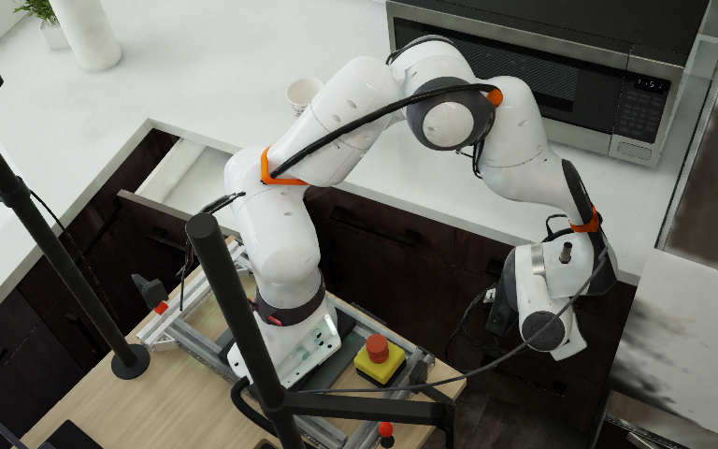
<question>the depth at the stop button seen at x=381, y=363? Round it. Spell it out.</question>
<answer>One hundred thirty-nine centimetres.</answer>
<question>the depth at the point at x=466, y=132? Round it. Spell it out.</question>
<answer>One hundred five centimetres.</answer>
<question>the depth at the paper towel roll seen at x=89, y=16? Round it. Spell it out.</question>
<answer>One hundred ninety-three centimetres.</answer>
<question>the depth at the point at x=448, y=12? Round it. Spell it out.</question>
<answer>One hundred fifty-nine centimetres.</answer>
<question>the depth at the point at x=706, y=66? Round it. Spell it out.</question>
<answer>One hundred eighty centimetres.</answer>
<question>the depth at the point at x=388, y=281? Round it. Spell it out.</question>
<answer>Two hundred one centimetres.</answer>
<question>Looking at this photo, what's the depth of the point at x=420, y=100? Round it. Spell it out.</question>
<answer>One hundred two centimetres.</answer>
